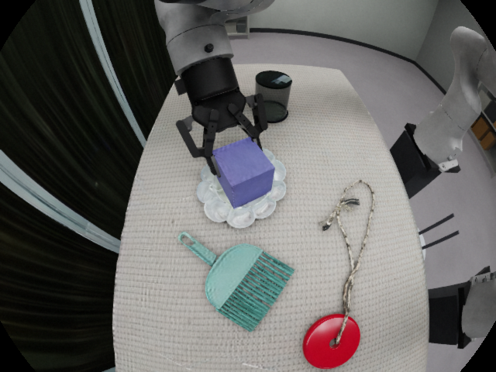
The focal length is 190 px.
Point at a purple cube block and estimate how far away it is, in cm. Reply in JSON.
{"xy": [234, 160], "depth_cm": 27.9}
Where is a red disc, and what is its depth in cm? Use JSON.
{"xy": [334, 358], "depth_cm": 19.2}
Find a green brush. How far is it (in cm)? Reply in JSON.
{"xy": [224, 280], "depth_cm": 26.9}
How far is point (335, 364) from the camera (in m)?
0.186
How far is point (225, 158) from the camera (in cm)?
28.0
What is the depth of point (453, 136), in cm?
29.1
